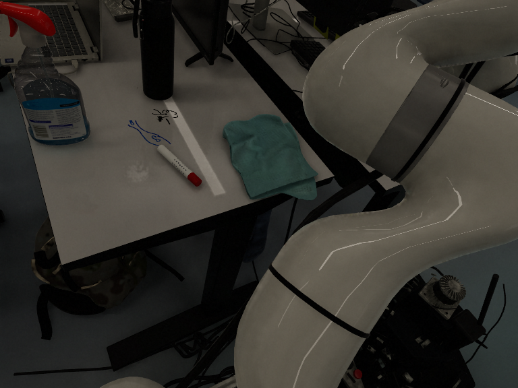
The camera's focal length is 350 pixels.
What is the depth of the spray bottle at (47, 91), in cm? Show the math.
Actual size ≈ 20.3 cm
Endpoints: (33, 47), (66, 145)
Apparent size = sqrt((66 - 33)^2 + (145 - 47)^2) = 103 px
Depth = focal length * actual size / apparent size = 350 * 20.3 / 103 = 69.0 cm
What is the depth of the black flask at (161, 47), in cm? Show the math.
Actual size ≈ 7.8 cm
Endpoints: (140, 50), (174, 46)
Apparent size = sqrt((174 - 140)^2 + (50 - 46)^2) = 34 px
Depth = focal length * actual size / apparent size = 350 * 7.8 / 34 = 80.3 cm
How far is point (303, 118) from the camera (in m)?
0.992
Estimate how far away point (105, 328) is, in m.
1.254
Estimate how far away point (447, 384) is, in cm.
121.2
